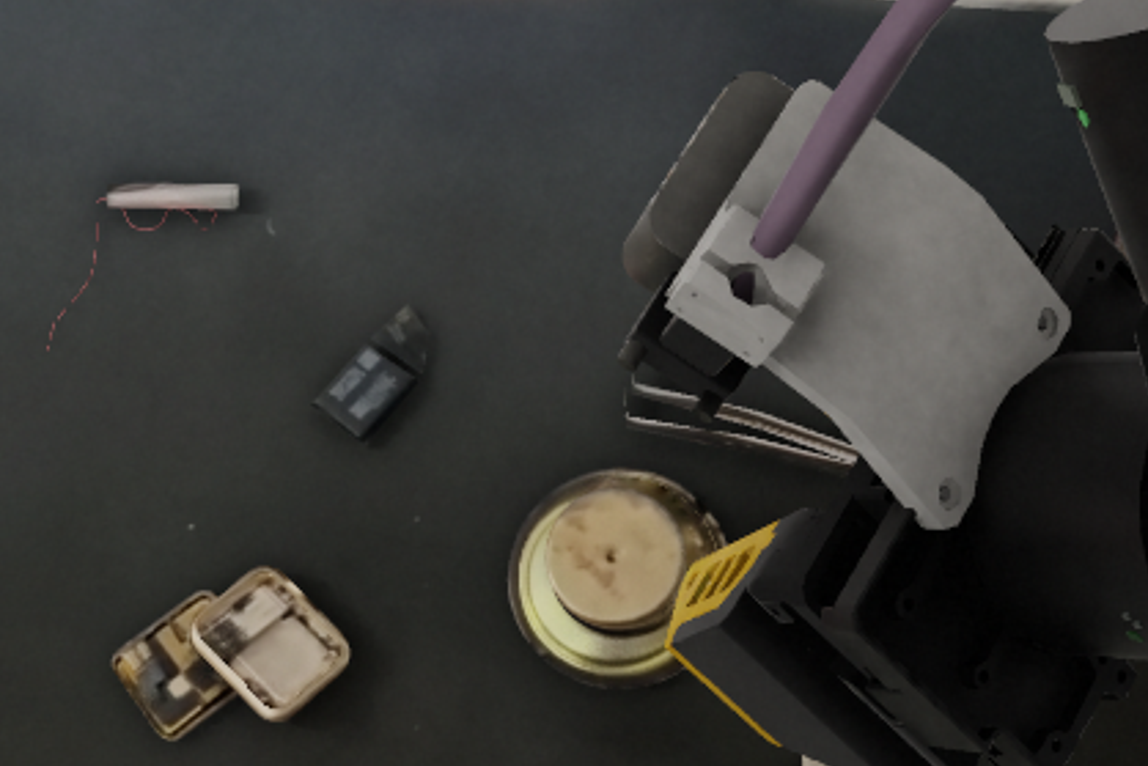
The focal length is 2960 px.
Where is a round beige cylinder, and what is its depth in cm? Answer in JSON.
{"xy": [611, 635], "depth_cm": 84.4}
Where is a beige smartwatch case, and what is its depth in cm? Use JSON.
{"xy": [265, 621], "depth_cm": 86.0}
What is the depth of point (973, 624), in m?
0.55
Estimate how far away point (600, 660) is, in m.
0.85
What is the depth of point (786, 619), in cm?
55.8
